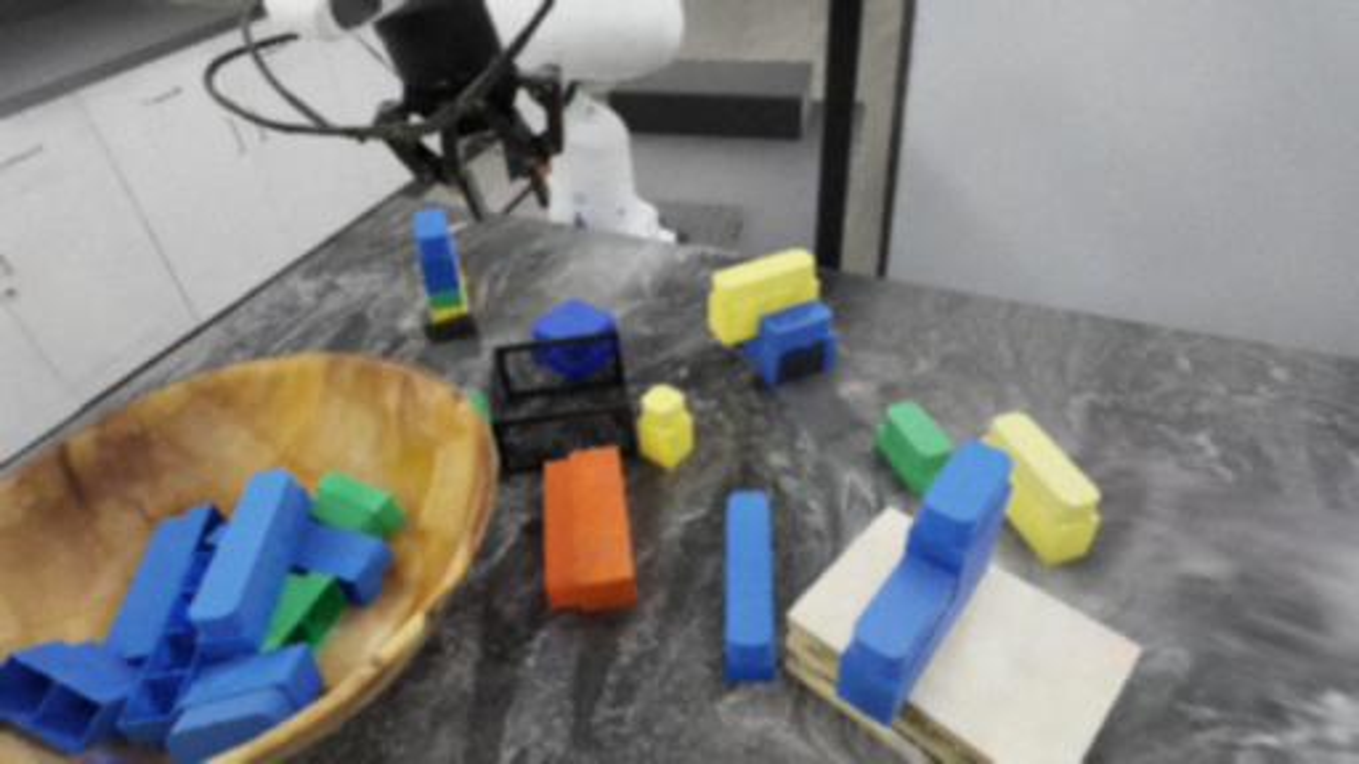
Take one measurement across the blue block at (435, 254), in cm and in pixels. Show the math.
Physical span ≈ 8.0 cm
Endpoints: (427, 210), (443, 291)
Apparent span = √((443 - 427)² + (291 - 210)²) = 83 px
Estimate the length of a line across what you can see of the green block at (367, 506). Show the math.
Physical span ≈ 6.8 cm
Endpoints: (316, 494), (405, 516)
Apparent span = √((405 - 316)² + (516 - 494)²) = 92 px
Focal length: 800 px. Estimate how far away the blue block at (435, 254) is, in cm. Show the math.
Depth = focal length · physical span / apparent span = 800 · 8.0 / 83 = 77.1 cm
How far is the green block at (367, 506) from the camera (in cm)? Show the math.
Depth = focal length · physical span / apparent span = 800 · 6.8 / 92 = 59.1 cm
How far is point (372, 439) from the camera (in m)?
0.642
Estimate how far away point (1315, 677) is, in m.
0.484
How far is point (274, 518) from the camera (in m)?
0.532
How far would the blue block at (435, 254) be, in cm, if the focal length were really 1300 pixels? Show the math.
Depth = focal length · physical span / apparent span = 1300 · 8.0 / 83 = 125.3 cm
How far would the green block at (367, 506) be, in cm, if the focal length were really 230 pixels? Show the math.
Depth = focal length · physical span / apparent span = 230 · 6.8 / 92 = 17.0 cm
